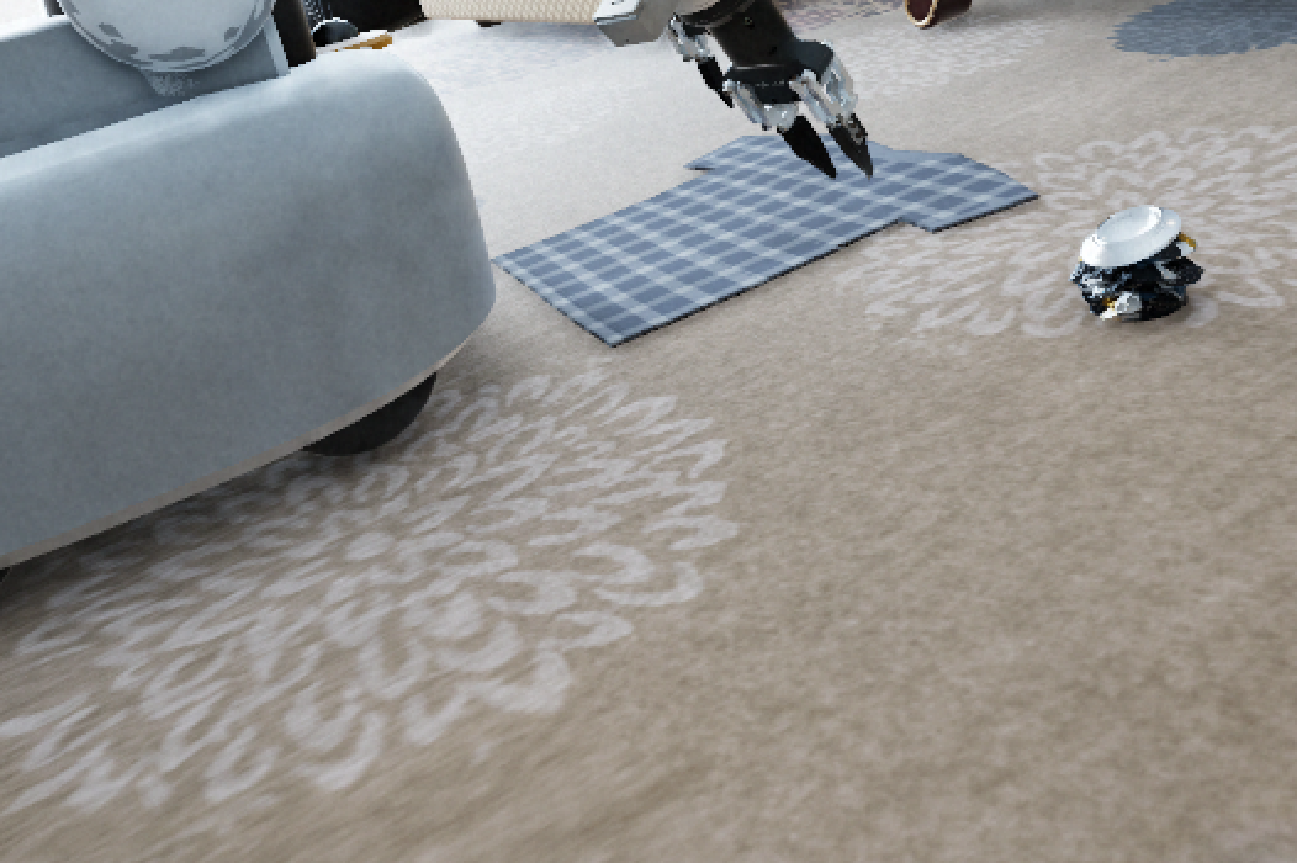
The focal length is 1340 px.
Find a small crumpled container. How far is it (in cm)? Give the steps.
Position in the image: (1142, 250)
Edges: (1087, 302), (1185, 234)
Span in pixels = √((1185 - 1087)² + (302 - 234)²) = 119 px
Actual span ≈ 7.3 cm
Depth = focal length · actual span / span in pixels = 1340 · 7.3 / 119 = 82.2 cm
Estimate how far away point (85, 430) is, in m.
0.773
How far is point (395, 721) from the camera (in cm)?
63.2
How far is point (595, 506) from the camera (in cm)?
78.1
